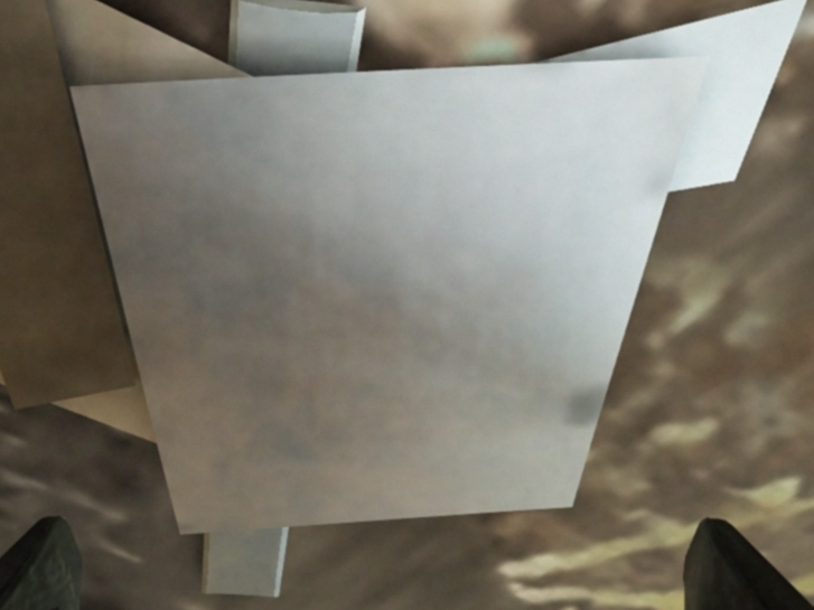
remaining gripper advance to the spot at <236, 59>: 25 mm
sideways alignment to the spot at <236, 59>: 18 mm left
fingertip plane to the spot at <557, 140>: 20 mm
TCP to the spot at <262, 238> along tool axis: 18 mm
